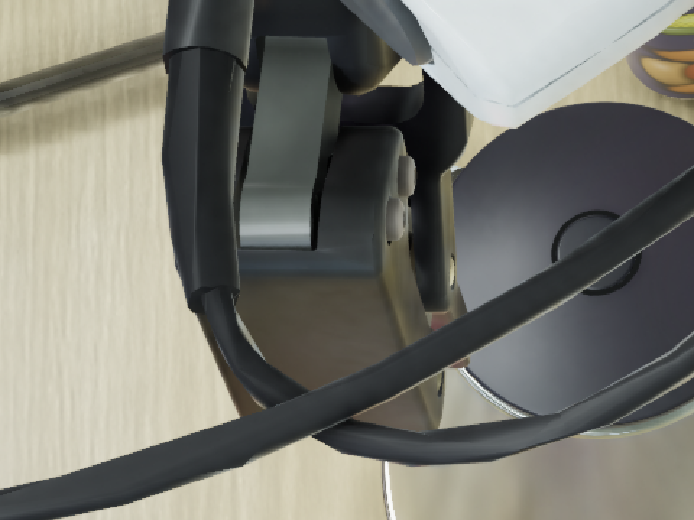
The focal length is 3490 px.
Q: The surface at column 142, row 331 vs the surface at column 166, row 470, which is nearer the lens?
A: Between the surface at column 142, row 331 and the surface at column 166, row 470, the one closer to the camera is the surface at column 166, row 470.
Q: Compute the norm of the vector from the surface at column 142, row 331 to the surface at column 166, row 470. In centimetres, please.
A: Measured in 3D, the distance from the surface at column 142, row 331 to the surface at column 166, row 470 is 64.1 cm.
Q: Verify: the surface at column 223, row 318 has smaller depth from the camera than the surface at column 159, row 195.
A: yes
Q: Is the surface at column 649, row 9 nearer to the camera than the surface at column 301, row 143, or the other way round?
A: Weighing the surface at column 301, row 143 against the surface at column 649, row 9 for camera distance, the nearer is the surface at column 649, row 9.
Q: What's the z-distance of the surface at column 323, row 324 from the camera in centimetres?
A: The depth of the surface at column 323, row 324 is 44.8 cm.
